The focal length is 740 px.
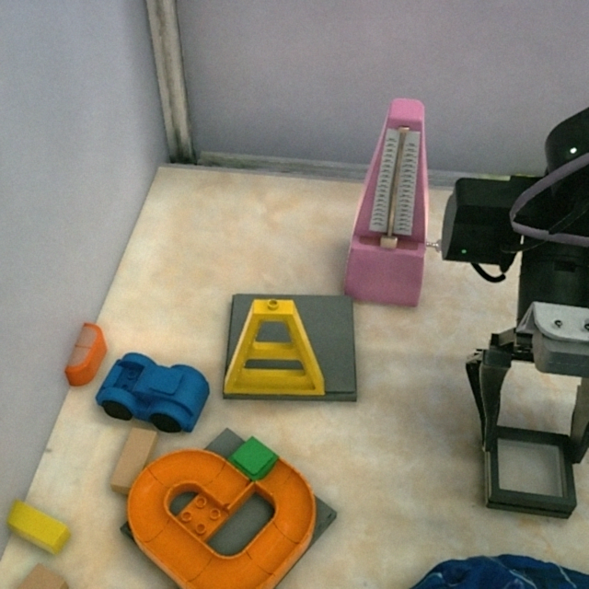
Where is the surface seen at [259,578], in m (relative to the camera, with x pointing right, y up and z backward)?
(-0.027, -0.218, -0.570)

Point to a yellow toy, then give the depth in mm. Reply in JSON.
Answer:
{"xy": [305, 377], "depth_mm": 685}

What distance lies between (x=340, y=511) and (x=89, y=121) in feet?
1.400

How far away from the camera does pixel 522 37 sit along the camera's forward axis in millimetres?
825

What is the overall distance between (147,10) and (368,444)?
0.538m

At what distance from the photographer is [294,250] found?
845 millimetres

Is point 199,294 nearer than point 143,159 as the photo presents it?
Yes

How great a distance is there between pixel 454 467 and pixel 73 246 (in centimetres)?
40.3

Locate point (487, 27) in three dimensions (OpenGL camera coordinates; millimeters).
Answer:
(214, 297, -821)

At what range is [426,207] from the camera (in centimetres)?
75.7

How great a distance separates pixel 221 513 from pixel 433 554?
0.177 m

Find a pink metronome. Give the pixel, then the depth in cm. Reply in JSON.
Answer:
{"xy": [386, 231], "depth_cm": 75.3}

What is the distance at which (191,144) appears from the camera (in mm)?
989

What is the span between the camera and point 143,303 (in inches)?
31.08

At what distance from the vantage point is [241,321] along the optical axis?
29.66 inches

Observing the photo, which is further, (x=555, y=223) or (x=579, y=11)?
(x=579, y=11)

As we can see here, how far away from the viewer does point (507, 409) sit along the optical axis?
70.1 centimetres

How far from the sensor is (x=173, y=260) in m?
0.833

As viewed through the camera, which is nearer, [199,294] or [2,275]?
[2,275]

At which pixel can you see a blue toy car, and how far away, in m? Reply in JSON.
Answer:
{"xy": [135, 373], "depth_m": 0.698}
